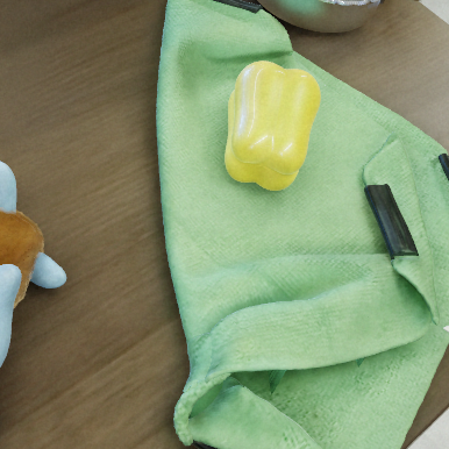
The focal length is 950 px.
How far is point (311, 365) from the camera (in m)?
0.396
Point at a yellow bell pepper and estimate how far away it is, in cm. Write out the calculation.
Pixel: (263, 156)
Opposite edges: (252, 182), (283, 68)
Size in pixels = √((283 − 252)² + (182 − 68)²) = 118 px
Actual size ≈ 5.9 cm
Depth = focal length × actual size / size in pixels = 950 × 5.9 / 118 = 47.5 cm
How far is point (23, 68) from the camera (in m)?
0.506
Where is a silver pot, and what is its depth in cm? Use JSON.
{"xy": [325, 12], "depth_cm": 57.0}
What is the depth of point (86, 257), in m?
0.435
